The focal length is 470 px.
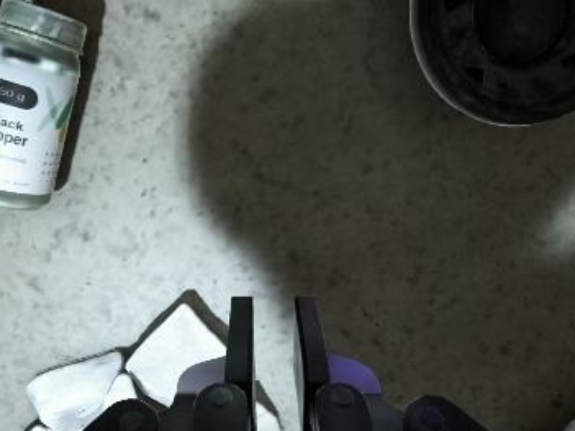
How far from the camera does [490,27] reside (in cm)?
21.1

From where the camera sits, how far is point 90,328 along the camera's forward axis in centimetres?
28.3

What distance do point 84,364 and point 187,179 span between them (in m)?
0.13

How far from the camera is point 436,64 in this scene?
0.20 m

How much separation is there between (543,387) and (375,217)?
0.15 metres

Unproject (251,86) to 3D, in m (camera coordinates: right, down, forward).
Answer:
(-0.022, -0.075, 0.259)

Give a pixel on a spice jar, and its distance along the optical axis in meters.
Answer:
(28, 82), 0.211 meters

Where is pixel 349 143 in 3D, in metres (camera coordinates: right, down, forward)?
(0.034, -0.043, 0.268)

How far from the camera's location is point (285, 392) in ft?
0.98

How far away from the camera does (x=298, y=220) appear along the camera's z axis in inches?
10.87

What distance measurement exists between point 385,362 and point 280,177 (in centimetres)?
13.1

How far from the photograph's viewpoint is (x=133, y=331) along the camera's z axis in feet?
0.94

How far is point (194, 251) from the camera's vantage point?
27.7 centimetres

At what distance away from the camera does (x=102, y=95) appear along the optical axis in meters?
0.26
